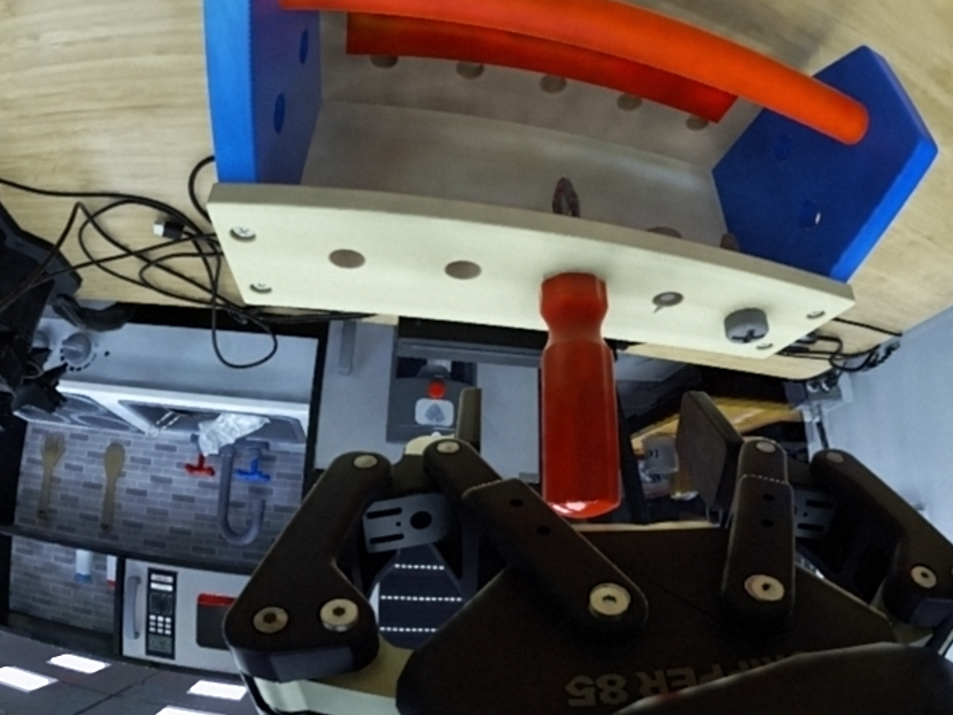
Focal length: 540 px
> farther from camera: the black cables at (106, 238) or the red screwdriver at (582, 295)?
The black cables.
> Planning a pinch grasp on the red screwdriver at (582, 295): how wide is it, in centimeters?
2.4 centimeters.
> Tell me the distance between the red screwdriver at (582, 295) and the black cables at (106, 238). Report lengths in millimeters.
373 millimeters.
